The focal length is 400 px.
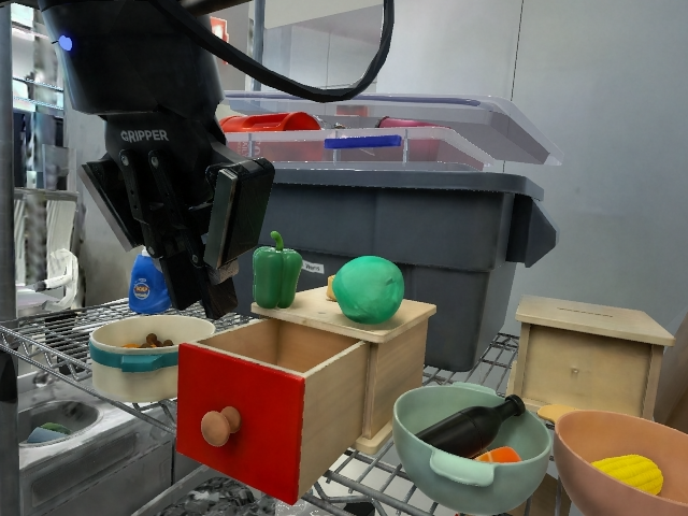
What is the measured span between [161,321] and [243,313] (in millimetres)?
238

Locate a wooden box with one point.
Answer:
(232, 406)

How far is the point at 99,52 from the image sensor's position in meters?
0.18

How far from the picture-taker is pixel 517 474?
0.26 meters

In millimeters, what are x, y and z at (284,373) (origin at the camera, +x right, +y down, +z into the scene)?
(-40, 77, 271)

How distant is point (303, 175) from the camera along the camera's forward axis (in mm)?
589

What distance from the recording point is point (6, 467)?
640 millimetres

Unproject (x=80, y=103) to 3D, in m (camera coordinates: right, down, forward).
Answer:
(-0.127, -0.075, 0.200)

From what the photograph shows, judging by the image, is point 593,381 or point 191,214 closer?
point 191,214

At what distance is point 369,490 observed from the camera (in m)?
0.30

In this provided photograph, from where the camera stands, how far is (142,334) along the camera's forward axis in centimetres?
50.8

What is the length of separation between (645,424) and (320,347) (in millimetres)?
286

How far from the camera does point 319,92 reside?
15.6 centimetres

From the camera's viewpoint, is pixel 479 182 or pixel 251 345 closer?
pixel 251 345

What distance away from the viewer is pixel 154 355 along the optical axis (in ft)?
1.32

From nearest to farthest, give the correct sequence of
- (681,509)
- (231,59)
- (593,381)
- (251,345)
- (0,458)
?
(231,59) < (681,509) < (251,345) < (593,381) < (0,458)

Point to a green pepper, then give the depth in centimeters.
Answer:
(267, 260), 37.8 centimeters

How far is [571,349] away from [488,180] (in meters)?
0.21

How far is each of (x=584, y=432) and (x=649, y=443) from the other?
4.9 cm
